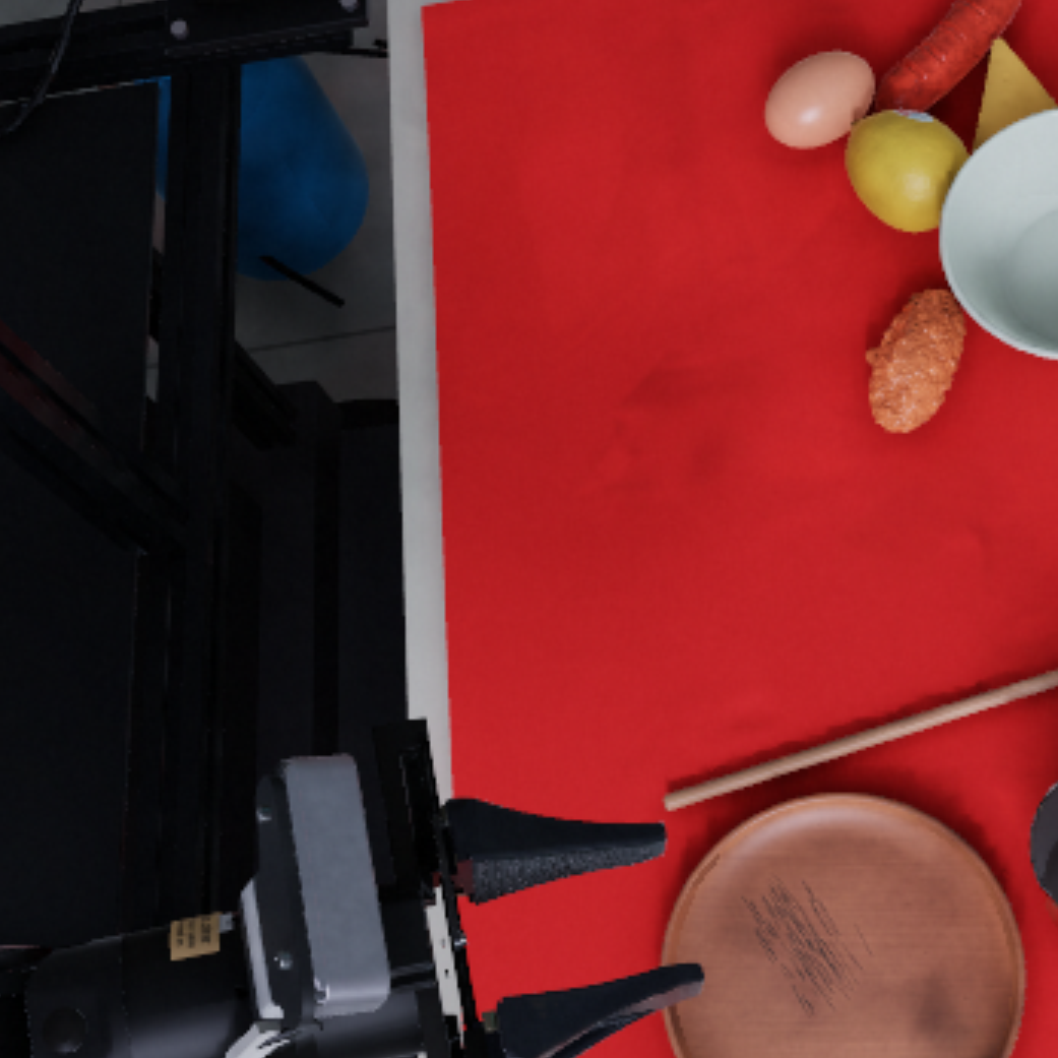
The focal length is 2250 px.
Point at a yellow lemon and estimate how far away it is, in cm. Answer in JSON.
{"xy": [928, 163], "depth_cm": 104.2}
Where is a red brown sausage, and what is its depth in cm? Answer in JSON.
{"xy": [1001, 1], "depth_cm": 110.1}
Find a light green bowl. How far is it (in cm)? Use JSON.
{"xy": [1053, 224], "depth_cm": 106.4}
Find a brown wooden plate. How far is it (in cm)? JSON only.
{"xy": [846, 940], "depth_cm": 94.9}
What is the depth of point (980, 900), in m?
0.943
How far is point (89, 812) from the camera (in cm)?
106.2
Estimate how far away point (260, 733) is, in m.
1.594
